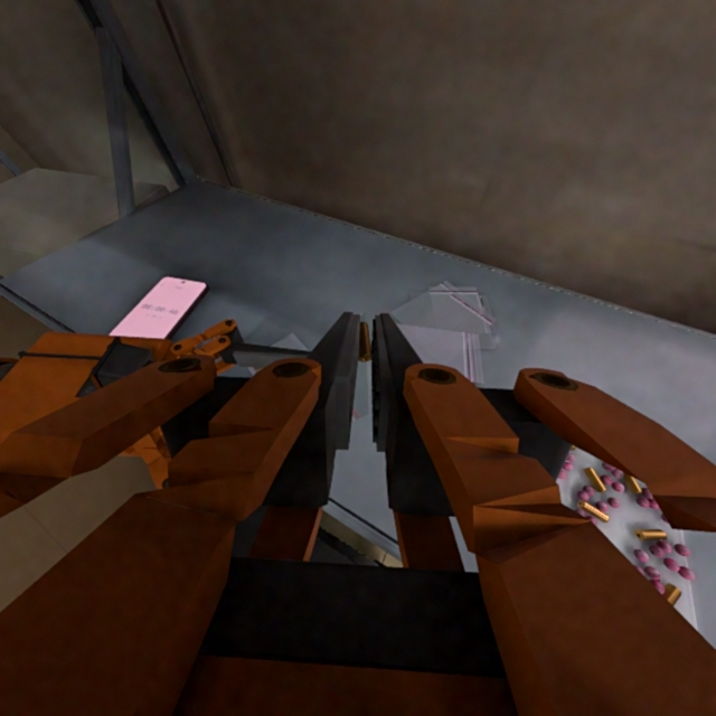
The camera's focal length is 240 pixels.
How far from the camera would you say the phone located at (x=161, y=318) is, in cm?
Approx. 31.5 centimetres
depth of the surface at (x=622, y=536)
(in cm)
Approx. 19.8 centimetres
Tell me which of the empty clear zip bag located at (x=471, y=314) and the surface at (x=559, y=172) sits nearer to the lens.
The empty clear zip bag located at (x=471, y=314)
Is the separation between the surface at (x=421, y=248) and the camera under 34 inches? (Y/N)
Y
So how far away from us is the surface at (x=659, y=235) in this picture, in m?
Approx. 0.400 metres
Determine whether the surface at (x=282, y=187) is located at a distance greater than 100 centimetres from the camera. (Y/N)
N
